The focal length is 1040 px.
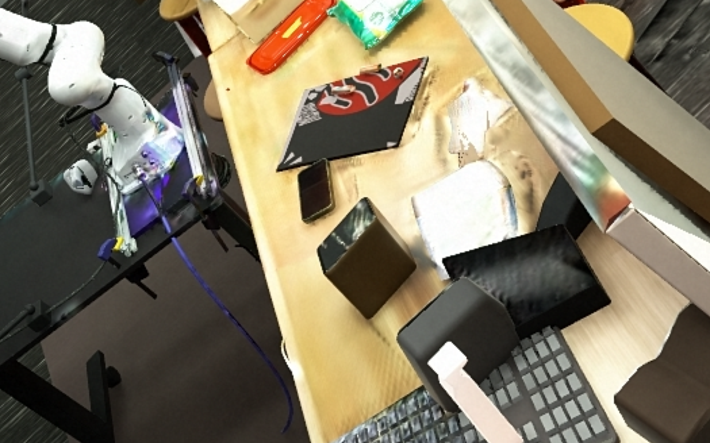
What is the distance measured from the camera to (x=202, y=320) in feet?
11.551

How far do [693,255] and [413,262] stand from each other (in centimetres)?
66.4

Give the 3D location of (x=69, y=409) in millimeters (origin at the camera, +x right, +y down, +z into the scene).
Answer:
(-842, 556, 3084)

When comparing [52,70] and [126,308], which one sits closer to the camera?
[52,70]

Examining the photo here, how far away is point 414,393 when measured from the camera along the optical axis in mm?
1476

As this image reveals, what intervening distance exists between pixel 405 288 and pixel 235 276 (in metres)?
1.989

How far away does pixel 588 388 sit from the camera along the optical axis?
132.4 centimetres

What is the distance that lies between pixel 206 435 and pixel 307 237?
149.7 cm

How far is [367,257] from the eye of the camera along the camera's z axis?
1.580 metres

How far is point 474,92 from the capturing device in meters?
1.830

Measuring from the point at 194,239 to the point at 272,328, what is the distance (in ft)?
2.313

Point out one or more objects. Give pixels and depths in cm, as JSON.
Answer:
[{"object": "dark box", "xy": [350, 249], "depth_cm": 155.7}, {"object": "crumpled white napkin", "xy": [465, 110], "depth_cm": 181.3}]

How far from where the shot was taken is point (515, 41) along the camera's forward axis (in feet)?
4.165

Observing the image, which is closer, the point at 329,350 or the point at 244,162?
the point at 329,350

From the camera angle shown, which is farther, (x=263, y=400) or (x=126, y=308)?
(x=126, y=308)

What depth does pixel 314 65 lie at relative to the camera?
2190 mm

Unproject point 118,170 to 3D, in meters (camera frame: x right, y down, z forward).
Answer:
(-0.598, -0.128, 2.620)

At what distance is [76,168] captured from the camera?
9.074ft
